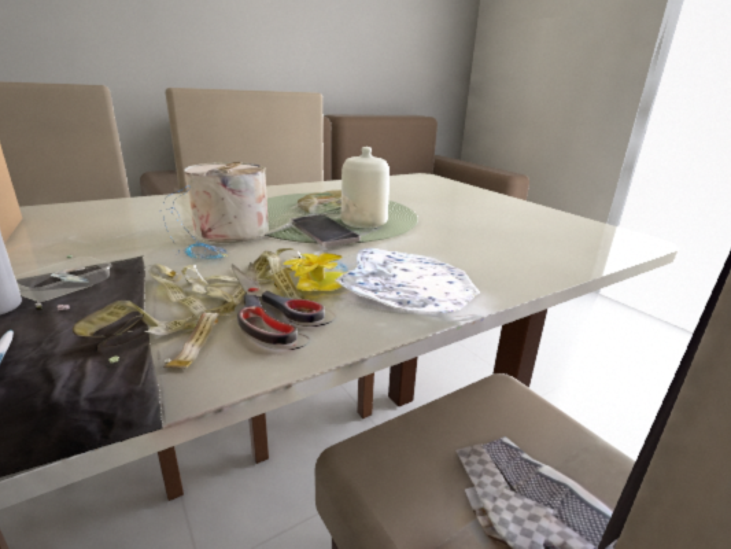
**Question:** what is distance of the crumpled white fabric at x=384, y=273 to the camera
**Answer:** 577 mm

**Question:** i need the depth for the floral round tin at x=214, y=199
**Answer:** 699 mm

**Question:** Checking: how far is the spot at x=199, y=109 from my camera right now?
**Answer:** 1224 mm

